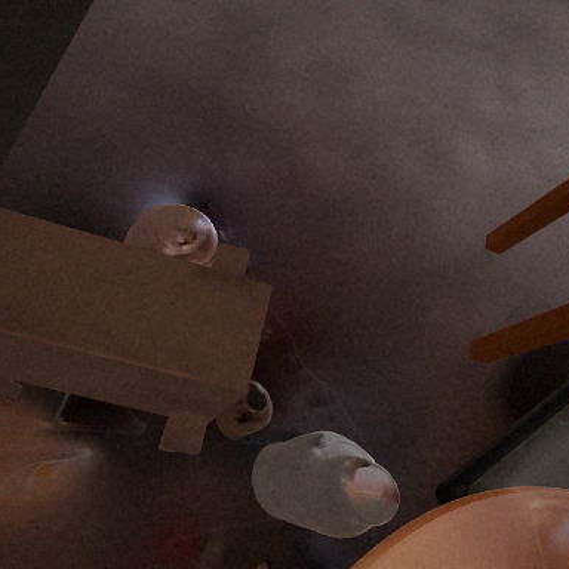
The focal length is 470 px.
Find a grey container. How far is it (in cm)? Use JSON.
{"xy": [320, 494], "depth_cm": 55.7}
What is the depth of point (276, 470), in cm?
67.7
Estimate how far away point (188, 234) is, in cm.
80.1
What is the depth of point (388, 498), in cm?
52.5
